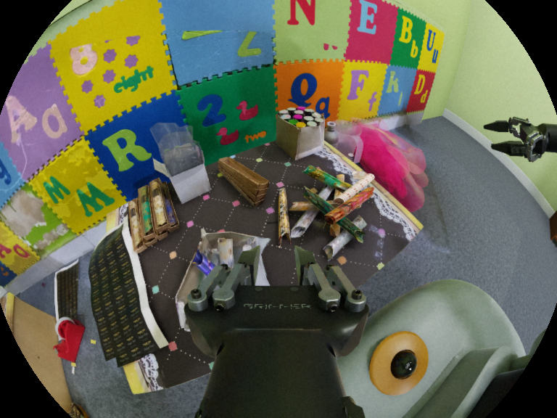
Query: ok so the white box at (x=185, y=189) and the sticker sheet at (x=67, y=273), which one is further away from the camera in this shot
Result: the sticker sheet
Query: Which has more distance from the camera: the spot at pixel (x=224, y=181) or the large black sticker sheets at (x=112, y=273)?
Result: the spot at pixel (x=224, y=181)
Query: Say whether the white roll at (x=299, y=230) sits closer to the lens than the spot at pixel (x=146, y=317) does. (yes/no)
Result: no
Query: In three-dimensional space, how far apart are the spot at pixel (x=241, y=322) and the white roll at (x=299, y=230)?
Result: 0.26 m
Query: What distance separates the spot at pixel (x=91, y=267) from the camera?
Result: 0.28 m
